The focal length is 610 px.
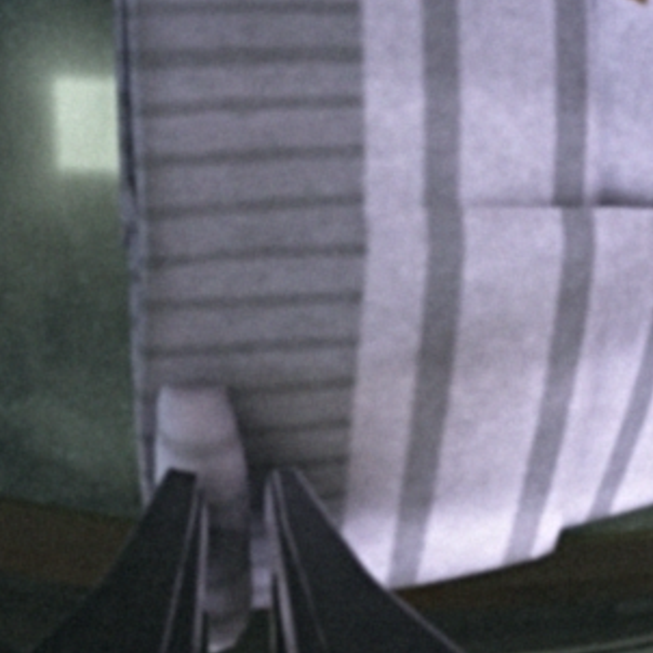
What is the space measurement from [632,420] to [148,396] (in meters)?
0.101

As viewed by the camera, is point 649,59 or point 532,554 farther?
point 532,554

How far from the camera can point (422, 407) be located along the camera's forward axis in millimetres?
101

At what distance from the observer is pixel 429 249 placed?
0.301ft

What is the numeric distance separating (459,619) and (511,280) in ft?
0.579

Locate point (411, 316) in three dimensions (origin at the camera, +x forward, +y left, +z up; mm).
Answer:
(95, -13, 1)

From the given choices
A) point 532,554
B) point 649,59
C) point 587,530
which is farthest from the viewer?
point 587,530

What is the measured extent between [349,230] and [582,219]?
0.141 ft

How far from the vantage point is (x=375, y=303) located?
92mm

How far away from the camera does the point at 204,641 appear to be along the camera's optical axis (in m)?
0.078

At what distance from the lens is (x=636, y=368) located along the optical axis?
116 mm

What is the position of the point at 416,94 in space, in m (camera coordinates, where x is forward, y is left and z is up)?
(0.085, -0.014, 0.034)

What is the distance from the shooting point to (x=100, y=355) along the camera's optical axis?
152 mm

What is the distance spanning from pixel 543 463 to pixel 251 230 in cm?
7.3

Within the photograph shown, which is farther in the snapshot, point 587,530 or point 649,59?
point 587,530

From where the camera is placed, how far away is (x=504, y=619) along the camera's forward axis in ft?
0.730

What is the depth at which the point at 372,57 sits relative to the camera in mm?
81
